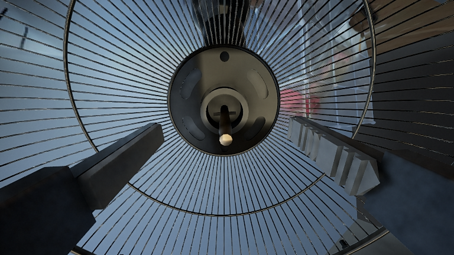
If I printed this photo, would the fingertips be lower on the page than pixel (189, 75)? yes
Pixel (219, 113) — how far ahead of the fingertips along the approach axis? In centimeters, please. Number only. 4.8
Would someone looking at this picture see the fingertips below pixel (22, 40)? yes
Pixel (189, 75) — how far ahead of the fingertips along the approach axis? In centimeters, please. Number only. 7.3
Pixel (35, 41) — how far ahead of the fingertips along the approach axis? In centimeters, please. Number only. 6.1
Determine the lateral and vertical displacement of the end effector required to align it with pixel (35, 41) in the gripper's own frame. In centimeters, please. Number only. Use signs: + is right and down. (-15.3, -5.5)
